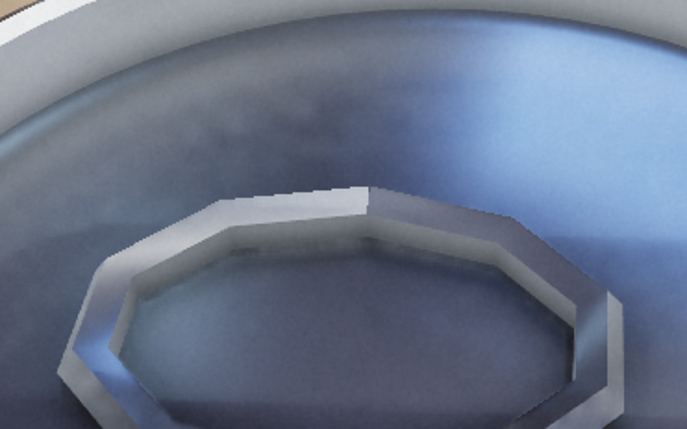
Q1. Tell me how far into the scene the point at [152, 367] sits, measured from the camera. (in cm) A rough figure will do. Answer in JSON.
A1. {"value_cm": 5}

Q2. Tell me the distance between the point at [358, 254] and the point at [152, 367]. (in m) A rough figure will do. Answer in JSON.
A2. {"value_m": 0.01}

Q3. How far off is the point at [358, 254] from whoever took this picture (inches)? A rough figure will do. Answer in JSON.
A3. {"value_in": 2}

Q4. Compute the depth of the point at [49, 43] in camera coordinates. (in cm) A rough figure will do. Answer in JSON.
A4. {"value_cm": 6}

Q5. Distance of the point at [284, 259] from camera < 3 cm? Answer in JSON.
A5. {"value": false}

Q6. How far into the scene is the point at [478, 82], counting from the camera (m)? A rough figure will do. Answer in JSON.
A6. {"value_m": 0.06}

